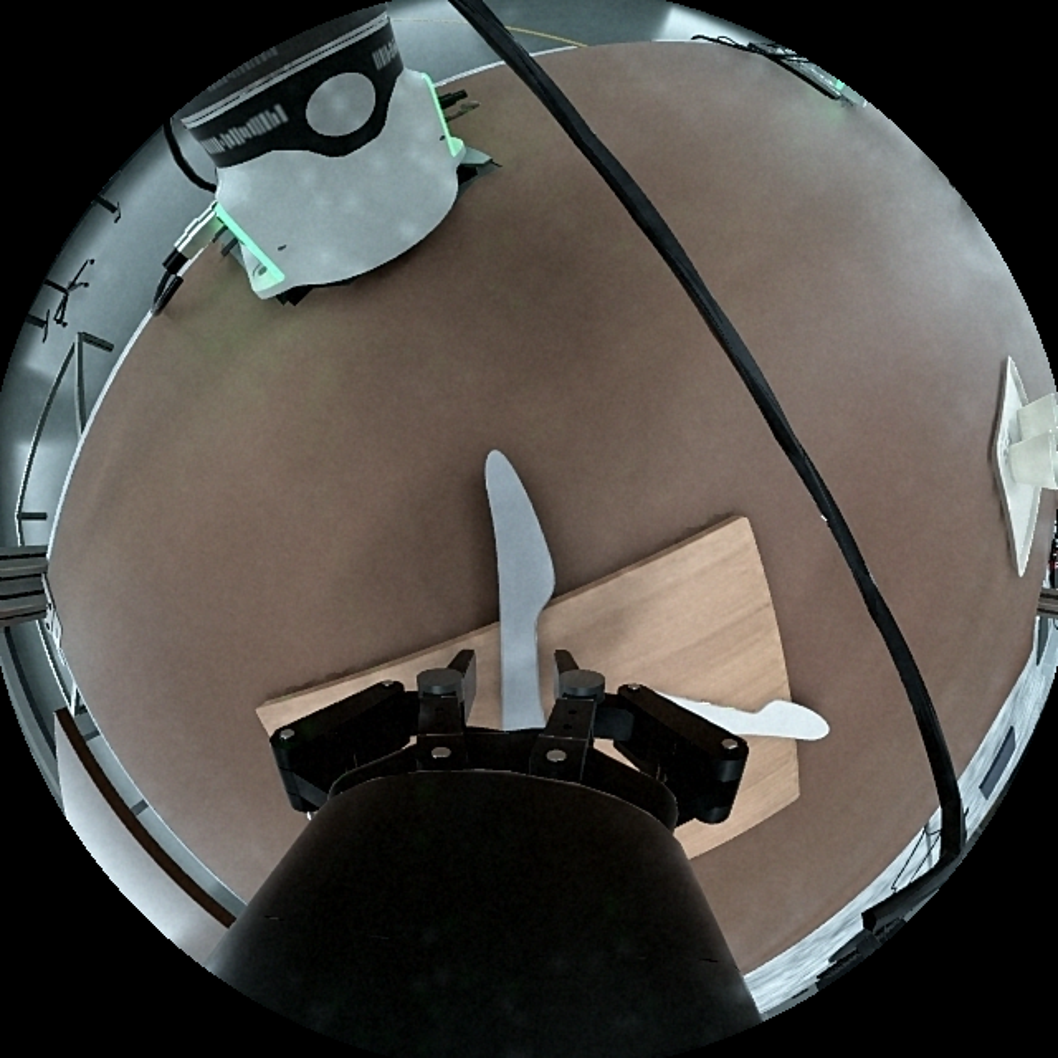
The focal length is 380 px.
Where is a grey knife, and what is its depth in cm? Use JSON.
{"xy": [519, 594], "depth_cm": 18.1}
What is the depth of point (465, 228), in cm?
19.6
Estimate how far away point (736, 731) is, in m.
0.182
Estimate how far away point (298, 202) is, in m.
0.114
